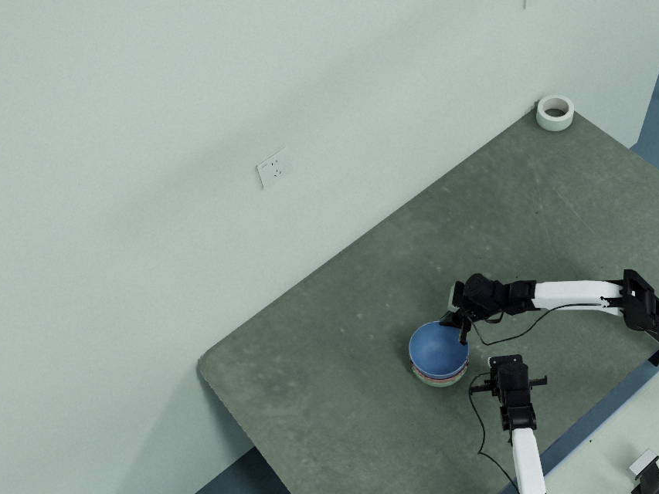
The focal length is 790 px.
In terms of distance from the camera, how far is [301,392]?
202.3 centimetres

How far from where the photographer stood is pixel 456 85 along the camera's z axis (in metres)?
2.066

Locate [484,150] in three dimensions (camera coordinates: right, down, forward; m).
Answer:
(0.470, -0.291, 2.367)

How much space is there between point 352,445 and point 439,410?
0.232 meters

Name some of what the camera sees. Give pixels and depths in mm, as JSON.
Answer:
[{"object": "white roll", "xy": [546, 122], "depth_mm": 2354}, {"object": "blue bowl", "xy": [429, 354], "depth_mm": 1973}]

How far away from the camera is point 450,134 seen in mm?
2213

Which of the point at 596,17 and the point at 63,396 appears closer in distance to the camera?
the point at 63,396

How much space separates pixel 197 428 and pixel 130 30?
1.404 m

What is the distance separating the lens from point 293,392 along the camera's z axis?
2.026 m

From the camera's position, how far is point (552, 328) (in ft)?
6.655

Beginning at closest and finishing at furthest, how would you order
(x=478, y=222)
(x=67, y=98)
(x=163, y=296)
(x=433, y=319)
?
(x=67, y=98) < (x=163, y=296) < (x=433, y=319) < (x=478, y=222)

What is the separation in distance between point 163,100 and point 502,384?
87.2 centimetres

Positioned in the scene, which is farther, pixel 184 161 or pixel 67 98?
pixel 184 161

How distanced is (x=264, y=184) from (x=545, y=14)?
0.940 m

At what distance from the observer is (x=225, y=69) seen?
1510 millimetres

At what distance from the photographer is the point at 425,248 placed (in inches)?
86.96

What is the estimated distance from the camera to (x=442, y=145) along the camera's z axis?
222.5 centimetres

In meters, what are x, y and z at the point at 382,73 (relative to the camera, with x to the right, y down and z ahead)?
(0.125, -0.405, 1.832)
